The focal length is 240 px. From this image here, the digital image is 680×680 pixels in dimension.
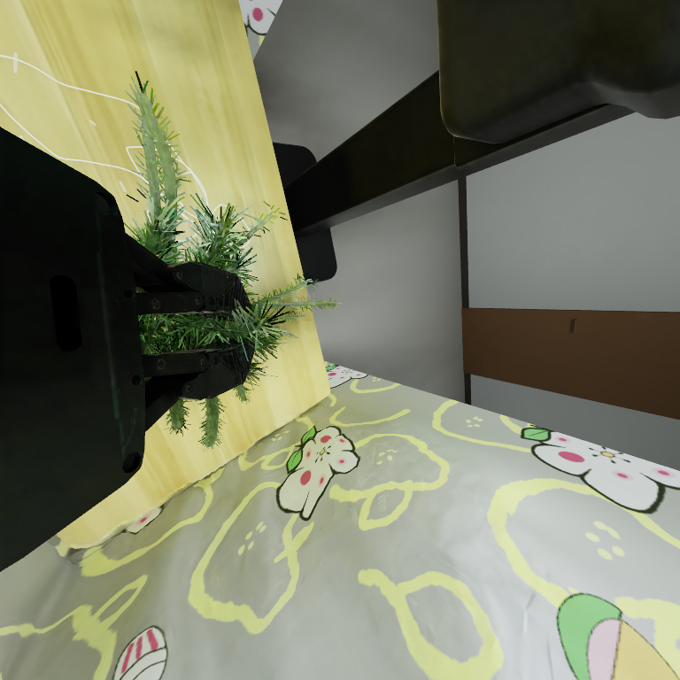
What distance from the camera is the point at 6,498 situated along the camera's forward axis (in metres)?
0.043

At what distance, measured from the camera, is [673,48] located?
16.0 cm

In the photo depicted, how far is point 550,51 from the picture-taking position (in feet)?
0.684

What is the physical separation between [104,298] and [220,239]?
123 millimetres

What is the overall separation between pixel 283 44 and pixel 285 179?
889 millimetres

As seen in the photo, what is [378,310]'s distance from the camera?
1970 mm

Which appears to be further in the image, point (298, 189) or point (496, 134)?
point (298, 189)

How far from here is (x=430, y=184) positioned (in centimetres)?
58.3

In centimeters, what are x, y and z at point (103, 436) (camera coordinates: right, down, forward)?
(-5.8, 2.4, 5.9)

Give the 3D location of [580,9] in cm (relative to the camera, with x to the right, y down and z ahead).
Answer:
(18.7, -25.8, 18.7)

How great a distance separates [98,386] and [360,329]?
182.2 cm

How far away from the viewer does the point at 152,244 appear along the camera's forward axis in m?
0.143

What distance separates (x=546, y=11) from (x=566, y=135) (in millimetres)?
325

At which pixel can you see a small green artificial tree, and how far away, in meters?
(155, 246), 0.145 meters

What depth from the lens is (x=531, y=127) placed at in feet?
1.009

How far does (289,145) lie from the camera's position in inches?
39.42

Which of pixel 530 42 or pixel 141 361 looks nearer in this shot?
pixel 141 361

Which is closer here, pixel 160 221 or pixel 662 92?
pixel 160 221
